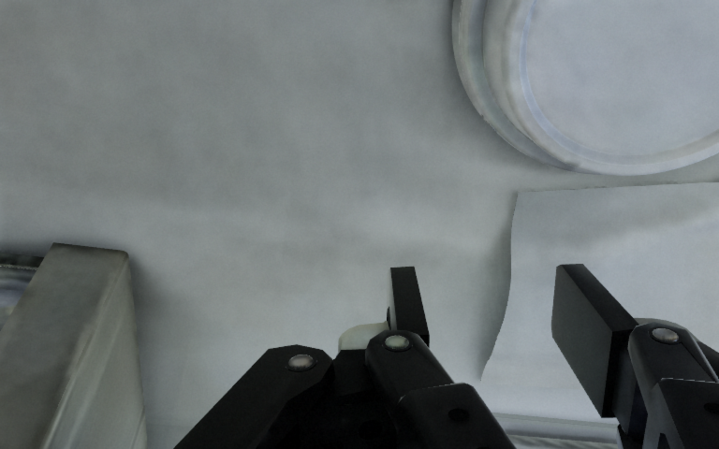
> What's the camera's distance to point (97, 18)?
15.8 centimetres
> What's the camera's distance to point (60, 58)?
16.4 centimetres
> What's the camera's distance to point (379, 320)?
22.6 centimetres
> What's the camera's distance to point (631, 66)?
14.9 centimetres
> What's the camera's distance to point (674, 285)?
21.2 centimetres
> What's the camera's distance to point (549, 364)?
23.5 centimetres
